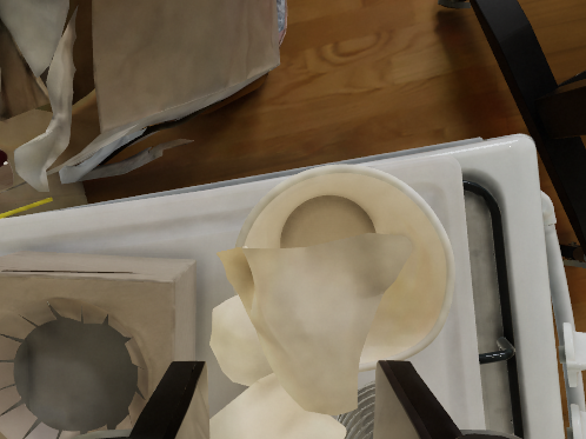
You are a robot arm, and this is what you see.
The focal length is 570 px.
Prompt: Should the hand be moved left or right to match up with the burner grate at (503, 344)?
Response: Right

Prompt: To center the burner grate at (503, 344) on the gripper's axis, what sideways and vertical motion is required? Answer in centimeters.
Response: 14.9 cm to the right / 6.8 cm down

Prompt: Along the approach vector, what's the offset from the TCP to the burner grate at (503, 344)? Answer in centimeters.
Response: Roughly 25.5 cm

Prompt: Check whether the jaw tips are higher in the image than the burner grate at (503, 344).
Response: No

